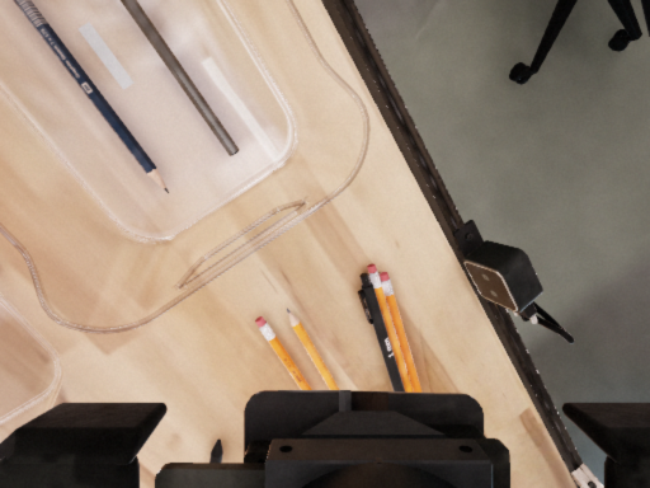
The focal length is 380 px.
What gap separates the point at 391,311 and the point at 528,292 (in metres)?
0.106

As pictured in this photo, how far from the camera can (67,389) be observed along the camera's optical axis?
28.1cm

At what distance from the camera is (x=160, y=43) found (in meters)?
0.230

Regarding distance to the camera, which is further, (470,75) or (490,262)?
(470,75)

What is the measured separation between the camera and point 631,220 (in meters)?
1.492

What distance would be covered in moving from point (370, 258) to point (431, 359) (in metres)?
0.120

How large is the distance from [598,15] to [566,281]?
3.037ft

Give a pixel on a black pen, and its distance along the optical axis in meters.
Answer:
(389, 357), 0.329 meters

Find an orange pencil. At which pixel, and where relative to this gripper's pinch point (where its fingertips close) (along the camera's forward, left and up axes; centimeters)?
(268, 336), offset (11.5, 5.6, 0.1)

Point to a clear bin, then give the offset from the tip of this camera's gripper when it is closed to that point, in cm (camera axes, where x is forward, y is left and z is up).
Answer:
[287, 120], offset (8.1, 3.7, 16.0)

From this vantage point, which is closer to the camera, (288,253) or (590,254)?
(288,253)

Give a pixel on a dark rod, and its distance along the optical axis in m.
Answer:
(140,20), 0.224 m

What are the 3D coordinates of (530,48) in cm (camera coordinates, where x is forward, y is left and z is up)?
(121.0, -65.2, 61.9)

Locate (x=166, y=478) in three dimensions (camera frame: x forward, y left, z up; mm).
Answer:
(97, 40, -59)

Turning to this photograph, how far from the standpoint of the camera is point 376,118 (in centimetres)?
28.3

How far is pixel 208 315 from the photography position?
0.958 feet

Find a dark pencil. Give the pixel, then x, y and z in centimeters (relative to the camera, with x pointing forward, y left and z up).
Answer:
(139, 156), at (24.3, 11.9, 5.5)

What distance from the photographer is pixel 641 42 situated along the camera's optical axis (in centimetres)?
129.9

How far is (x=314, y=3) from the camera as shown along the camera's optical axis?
254 mm

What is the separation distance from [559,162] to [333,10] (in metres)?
1.369

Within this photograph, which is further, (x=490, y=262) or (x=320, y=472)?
(x=490, y=262)

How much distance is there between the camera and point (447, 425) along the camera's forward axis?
0.373 feet
